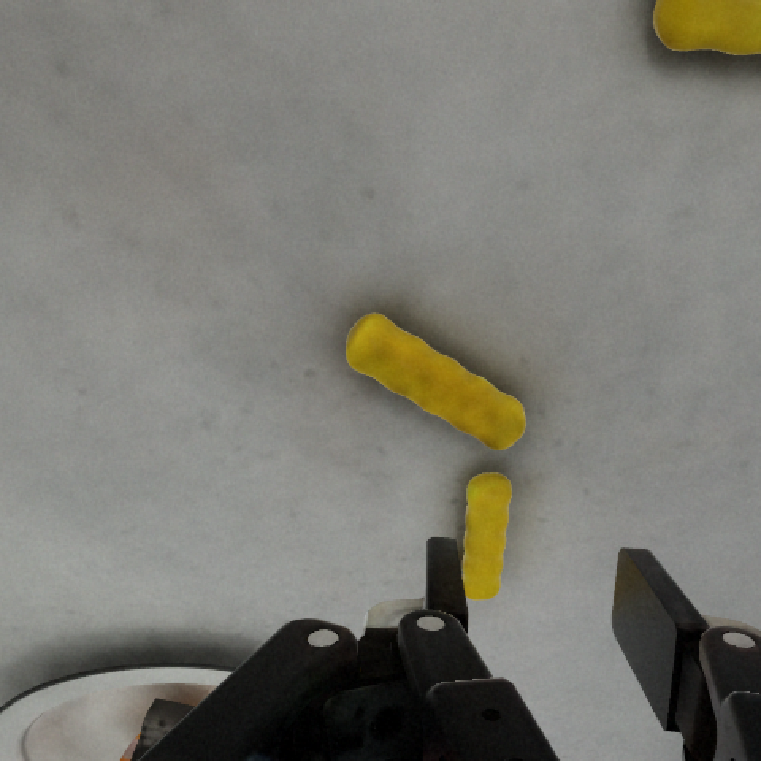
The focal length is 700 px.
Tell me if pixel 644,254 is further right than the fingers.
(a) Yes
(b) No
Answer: a
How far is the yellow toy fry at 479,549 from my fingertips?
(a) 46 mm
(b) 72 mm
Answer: a
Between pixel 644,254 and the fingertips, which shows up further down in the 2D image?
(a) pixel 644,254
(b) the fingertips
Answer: b
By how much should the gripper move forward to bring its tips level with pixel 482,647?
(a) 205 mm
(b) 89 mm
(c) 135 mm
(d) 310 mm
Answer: b
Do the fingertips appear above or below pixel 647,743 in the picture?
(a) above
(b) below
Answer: a
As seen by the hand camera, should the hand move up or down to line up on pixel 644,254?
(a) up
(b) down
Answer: a
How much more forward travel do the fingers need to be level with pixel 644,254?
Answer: 10 mm.
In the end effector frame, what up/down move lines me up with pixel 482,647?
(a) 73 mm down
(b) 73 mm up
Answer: a
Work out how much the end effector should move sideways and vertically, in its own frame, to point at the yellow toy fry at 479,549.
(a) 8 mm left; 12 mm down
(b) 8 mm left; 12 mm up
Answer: a
